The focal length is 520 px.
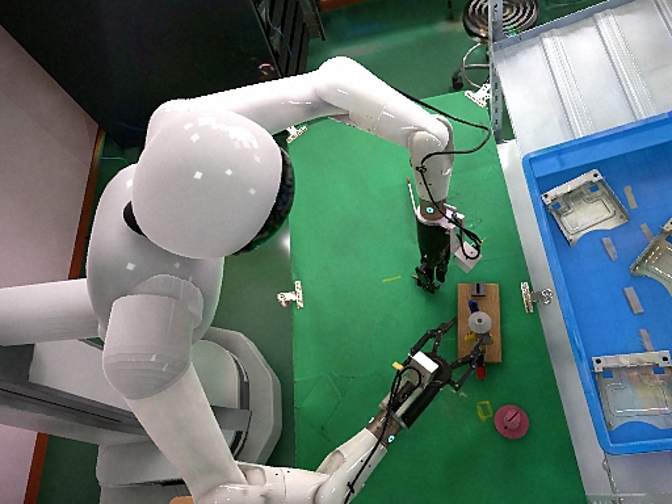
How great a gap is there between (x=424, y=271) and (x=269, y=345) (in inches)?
47.62

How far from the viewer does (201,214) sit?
0.611 meters

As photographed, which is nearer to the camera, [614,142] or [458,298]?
[614,142]

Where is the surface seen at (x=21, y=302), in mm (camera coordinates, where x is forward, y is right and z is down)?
(1125, -674, 108)

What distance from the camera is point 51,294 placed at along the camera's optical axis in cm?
111.7

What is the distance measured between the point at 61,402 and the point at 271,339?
0.964 metres

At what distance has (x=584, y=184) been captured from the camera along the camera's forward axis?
102.0 cm

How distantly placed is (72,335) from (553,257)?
3.222ft

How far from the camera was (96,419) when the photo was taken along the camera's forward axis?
159.0cm

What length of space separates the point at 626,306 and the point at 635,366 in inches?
4.14

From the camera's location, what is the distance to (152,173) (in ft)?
2.019

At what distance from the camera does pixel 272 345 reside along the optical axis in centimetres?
221.4

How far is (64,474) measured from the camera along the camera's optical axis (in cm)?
217.8

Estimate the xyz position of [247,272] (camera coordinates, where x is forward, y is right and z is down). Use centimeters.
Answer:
(239.2, -40.4, 9.3)

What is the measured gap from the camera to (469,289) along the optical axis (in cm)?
126.7

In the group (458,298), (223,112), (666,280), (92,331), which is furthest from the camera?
(458,298)

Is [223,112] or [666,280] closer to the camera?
[223,112]
